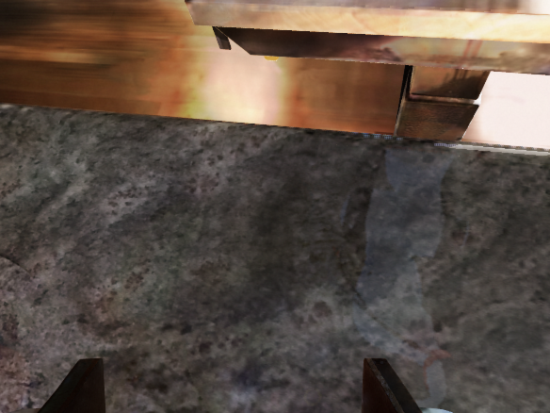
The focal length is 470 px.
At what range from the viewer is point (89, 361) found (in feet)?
0.468

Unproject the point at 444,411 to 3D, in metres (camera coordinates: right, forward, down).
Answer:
(0.045, 0.126, 0.056)

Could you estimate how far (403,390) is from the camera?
0.132m

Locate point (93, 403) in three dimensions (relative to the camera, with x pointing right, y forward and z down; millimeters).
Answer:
(-55, 137, 61)

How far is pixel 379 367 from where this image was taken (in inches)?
5.70

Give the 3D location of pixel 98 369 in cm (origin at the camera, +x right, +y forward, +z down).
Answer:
(-5.6, 14.2, 5.2)

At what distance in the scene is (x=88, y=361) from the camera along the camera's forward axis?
143 mm

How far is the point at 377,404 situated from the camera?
0.453ft

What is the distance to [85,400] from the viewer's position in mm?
130

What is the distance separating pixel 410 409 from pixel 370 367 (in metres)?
0.023

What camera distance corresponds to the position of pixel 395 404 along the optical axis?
125 mm

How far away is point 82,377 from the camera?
132 mm

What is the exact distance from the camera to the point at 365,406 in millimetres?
149
